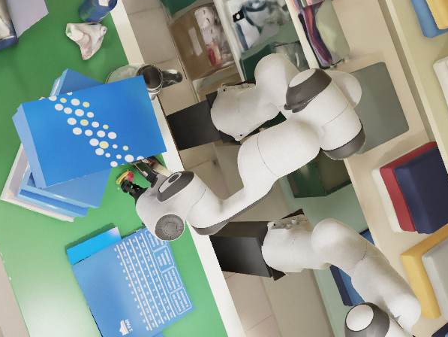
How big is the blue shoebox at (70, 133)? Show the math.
True span ≈ 31.2 cm
Endpoints: (24, 148), (153, 109)
Span in pixels = √((153 − 24)² + (148 − 109)²) = 135 px
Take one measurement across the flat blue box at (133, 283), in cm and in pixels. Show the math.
True span ≈ 30.0 cm
Endpoints: (87, 304), (176, 265)
Span in pixels = √((176 − 87)² + (304 − 265)²) = 97 px
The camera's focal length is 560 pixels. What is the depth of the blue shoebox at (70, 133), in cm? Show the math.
Distance from the camera = focal length × true span ÷ span in pixels = 560 × 31.2 ÷ 135 = 129.4 cm
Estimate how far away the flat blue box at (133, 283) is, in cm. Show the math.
Distance from the camera = focal length × true span ÷ span in pixels = 560 × 30.0 ÷ 97 = 173.2 cm
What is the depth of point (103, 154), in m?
1.266
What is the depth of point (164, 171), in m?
1.724
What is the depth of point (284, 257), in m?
1.756
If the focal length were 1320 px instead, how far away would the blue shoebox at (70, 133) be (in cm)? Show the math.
Distance from the camera = focal length × true span ÷ span in pixels = 1320 × 31.2 ÷ 135 = 305.1 cm
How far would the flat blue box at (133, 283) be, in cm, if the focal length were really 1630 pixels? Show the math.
Distance from the camera = focal length × true span ÷ span in pixels = 1630 × 30.0 ÷ 97 = 504.1 cm
